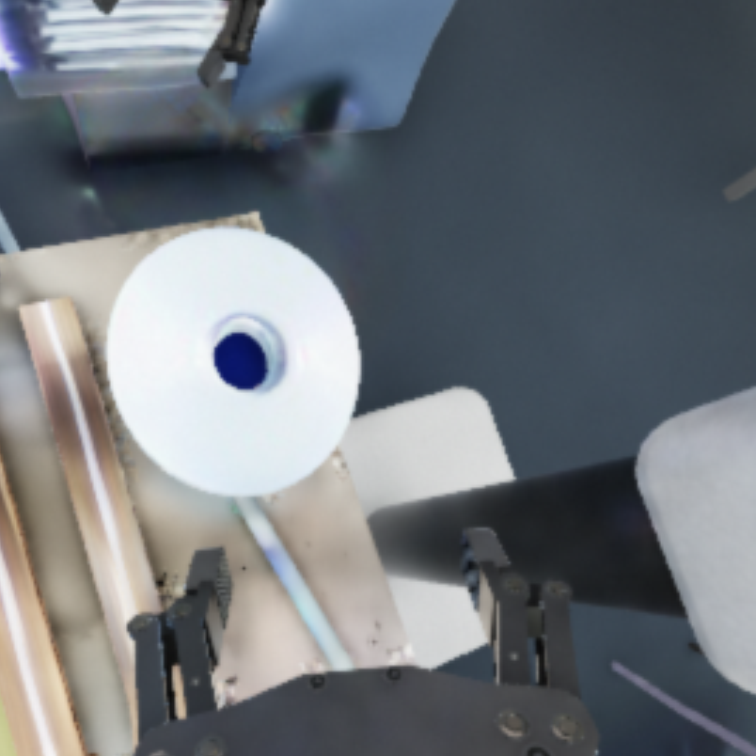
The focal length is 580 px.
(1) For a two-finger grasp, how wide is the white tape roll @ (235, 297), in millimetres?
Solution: About 139 millimetres.
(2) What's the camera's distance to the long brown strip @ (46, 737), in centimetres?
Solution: The camera is 33.1 centimetres from the long brown strip @ (46, 737).
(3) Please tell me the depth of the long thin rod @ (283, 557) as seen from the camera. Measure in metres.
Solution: Roughly 0.383 metres from the viewpoint.
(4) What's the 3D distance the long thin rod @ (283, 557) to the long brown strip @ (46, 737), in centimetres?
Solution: Close to 16.9 centimetres.
